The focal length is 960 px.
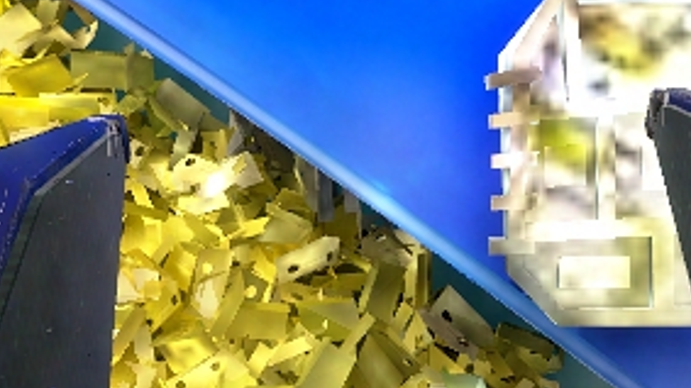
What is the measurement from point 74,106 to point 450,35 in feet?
0.230

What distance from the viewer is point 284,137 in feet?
0.497

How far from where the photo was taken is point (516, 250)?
0.125m

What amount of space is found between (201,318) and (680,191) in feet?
0.311

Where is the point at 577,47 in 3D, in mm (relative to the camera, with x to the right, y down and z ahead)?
(31, -19, 127)

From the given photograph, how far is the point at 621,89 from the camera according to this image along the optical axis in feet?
0.428

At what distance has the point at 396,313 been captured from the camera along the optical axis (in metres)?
0.167

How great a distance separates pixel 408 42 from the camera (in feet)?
0.487

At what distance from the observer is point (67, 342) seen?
79 mm

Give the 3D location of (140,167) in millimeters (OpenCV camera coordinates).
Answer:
(-38, -5, 180)

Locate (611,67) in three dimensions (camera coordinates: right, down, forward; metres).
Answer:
(0.036, -0.017, 0.131)

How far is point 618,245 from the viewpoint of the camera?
12.9cm

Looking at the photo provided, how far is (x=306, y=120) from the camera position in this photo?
152mm

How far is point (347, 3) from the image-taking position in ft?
0.496
